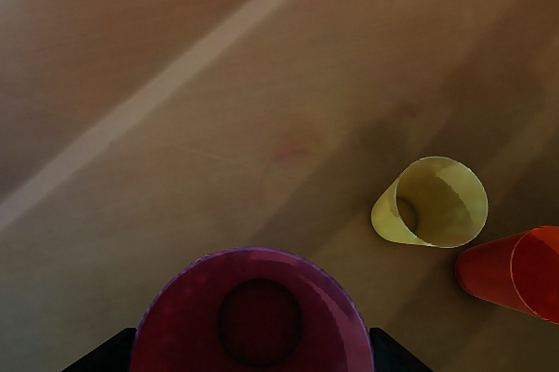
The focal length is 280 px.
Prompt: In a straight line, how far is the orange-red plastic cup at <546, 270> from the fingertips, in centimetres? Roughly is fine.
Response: 31 cm

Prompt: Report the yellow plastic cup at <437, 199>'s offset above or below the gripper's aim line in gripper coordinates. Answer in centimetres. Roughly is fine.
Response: down by 2 cm

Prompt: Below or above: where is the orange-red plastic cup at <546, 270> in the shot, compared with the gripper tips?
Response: above

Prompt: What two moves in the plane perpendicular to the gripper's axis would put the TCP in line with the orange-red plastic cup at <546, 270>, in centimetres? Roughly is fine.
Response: right by 26 cm, then down by 8 cm

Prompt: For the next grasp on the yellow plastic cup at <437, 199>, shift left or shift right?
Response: right

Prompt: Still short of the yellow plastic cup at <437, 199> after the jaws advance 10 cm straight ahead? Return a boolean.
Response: true

